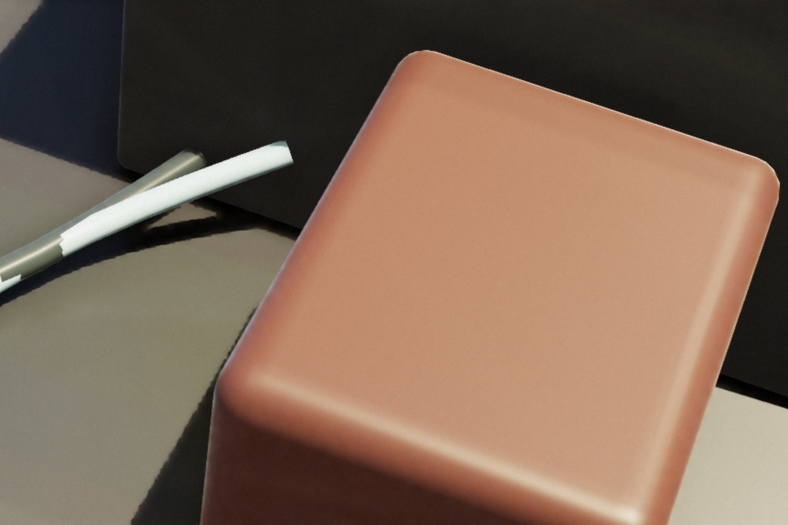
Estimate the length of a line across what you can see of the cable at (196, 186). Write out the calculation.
Actual size ≈ 5.1 cm
Edge pixels: (63, 241), (289, 149)
Size in the image = sqrt((289 - 63)^2 + (241 - 149)^2) = 244 px
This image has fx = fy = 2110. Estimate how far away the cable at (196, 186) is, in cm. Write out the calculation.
Distance from the camera = focal length * actual size / size in the image = 2110 * 5.1 / 244 = 44.1 cm
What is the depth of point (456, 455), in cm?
31.8
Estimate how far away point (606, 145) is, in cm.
37.0
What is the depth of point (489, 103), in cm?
37.5
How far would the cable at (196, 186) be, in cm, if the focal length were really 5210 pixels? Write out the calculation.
Distance from the camera = focal length * actual size / size in the image = 5210 * 5.1 / 244 = 108.9 cm
